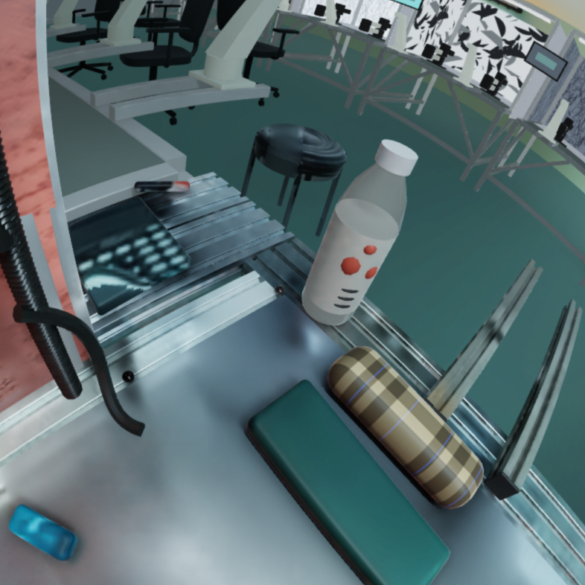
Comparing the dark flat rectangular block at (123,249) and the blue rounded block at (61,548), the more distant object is the dark flat rectangular block.
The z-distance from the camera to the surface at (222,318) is 37.2 centimeters.
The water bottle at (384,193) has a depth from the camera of 28.8 centimeters.
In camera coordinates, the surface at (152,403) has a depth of 28.8 centimeters.
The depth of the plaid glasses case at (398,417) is 28.9 centimeters.
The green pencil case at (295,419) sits 28.5 centimeters from the camera.
